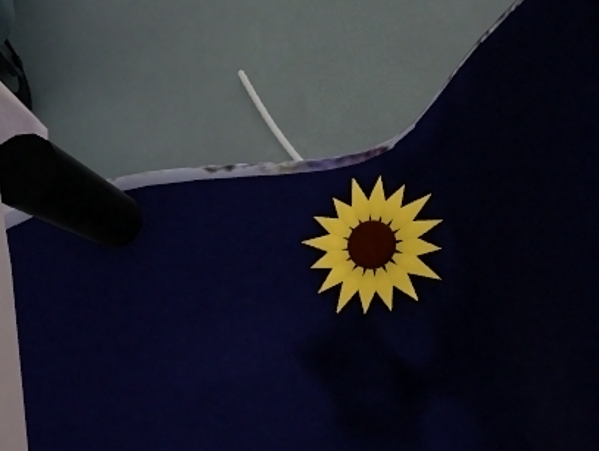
> Roughly how far is the yellow sunflower @ (378,240) from pixel (247,235) in the actual scene? I need it in cm.
around 10.1 cm
> Roughly how far is pixel (137,130) from pixel (143,136) in the actual scene? I need it in cm.
around 1.7 cm
> Roughly how far is pixel (5,31) from pixel (495,355) in the actual scene? I need it in cm.
around 84.5 cm
> Roughly how far is pixel (464,282) from pixel (323,392) in the actual scene? I need it in cm.
around 12.3 cm
